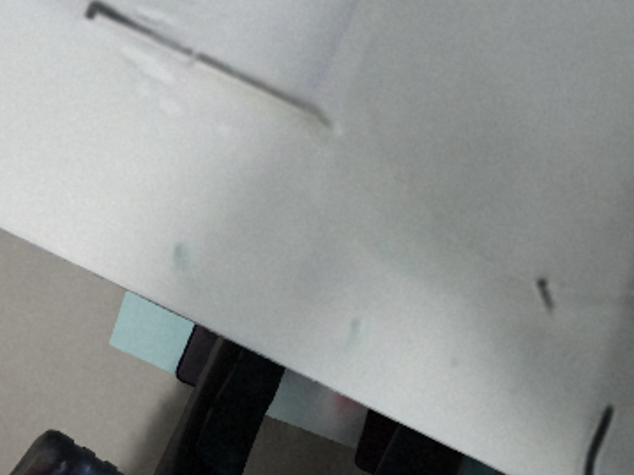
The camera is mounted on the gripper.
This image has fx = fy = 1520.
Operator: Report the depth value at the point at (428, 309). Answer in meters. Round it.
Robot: 0.51
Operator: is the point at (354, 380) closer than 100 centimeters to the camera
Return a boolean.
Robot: True
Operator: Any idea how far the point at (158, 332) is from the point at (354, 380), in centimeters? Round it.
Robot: 73
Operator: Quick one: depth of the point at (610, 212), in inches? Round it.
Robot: 20
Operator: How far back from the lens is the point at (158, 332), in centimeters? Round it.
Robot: 122
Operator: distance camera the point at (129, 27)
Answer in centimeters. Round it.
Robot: 50
